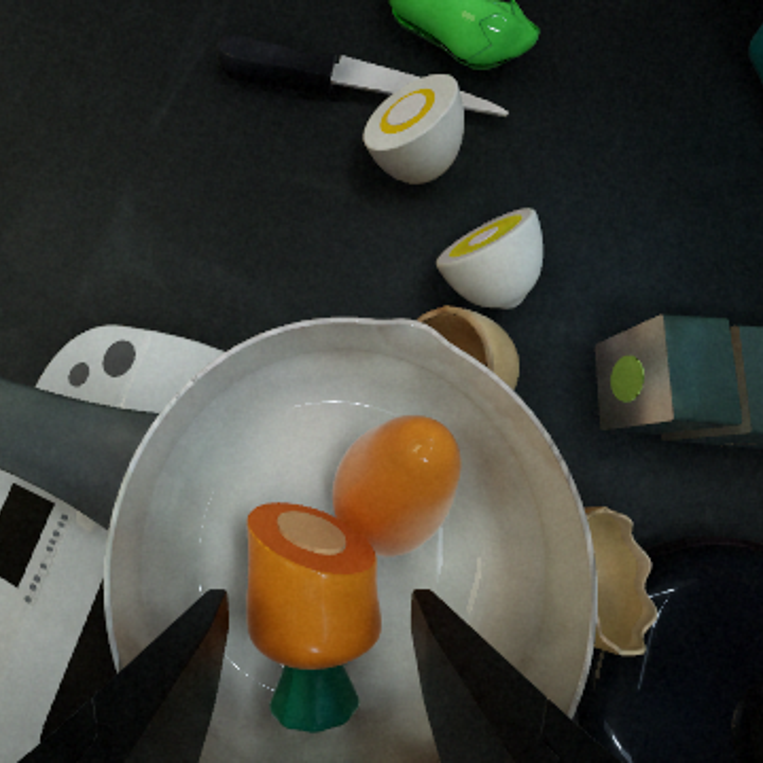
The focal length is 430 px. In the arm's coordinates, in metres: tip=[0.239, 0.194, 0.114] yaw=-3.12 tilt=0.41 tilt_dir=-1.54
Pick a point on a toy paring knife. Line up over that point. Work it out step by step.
Toy paring knife: at (318, 77)
Going straight down, the gripper lands at: (320, 578)
Gap right in the picture ≈ -0.001 m
Gap up in the picture ≈ 0.204 m
Picture right, in the arm's axes = (cos(yaw), sin(yaw)) = (cos(-3.12), sin(-3.12)) = (-1.000, -0.022)
Picture up, in the arm's axes = (-sin(yaw), cos(yaw)) = (0.022, -1.000)
Move = gap right × picture right + gap up × picture up = -0.001 × (-1.000, -0.022) + 0.204 × (0.022, -1.000) = (0.005, -0.204) m
Goal = tip + move = (0.239, 0.194) + (0.005, -0.204) = (0.244, -0.010) m
Length of the move = √(0.005² + (-0.204)²) = 0.204 m
Lined up already (within 0.02 m)? 0.204 ≥ 0.02, so no
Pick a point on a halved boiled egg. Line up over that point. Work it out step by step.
Halved boiled egg: at (405, 128)
Going straight down, the gripper lands at: (320, 578)
Gap right in the picture ≈ 0.032 m
Gap up in the picture ≈ 0.160 m
Picture right, in the arm's axes = (cos(yaw), sin(yaw)) = (cos(-3.12), sin(-3.12)) = (-1.000, -0.022)
Picture up, in the arm's axes = (-sin(yaw), cos(yaw)) = (0.022, -1.000)
Move = gap right × picture right + gap up × picture up = 0.032 × (-1.000, -0.022) + 0.160 × (0.022, -1.000) = (-0.028, -0.161) m
Goal = tip + move = (0.239, 0.194) + (-0.028, -0.161) = (0.211, 0.033) m
Length of the move = √((-0.028)² + (-0.161)²) = 0.163 m
Lined up already (within 0.02 m)? 0.163 ≥ 0.02, so no
